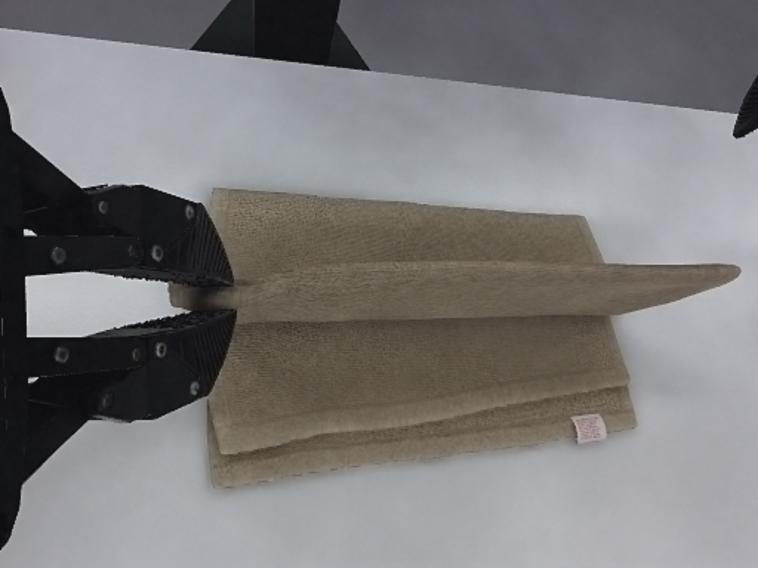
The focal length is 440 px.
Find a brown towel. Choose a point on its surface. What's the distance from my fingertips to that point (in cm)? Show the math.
Where the fingertips would meet: pixel (222, 296), depth ≈ 20.4 cm
Brown towel: pixel (481, 360), depth ≈ 33.4 cm
Forward = object depth − fingertip depth = 33.4 − 20.4 = 13.0 cm
Right of the fingertips ≈ 15.2 cm
Down from the fingertips ≈ 5.2 cm
Total distance = √(forward² + right² + down²) = √(13.0² + 15.2² + 5.2²) = 20.7 cm
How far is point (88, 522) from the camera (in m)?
0.244
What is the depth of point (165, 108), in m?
0.351
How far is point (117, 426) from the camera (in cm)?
26.4
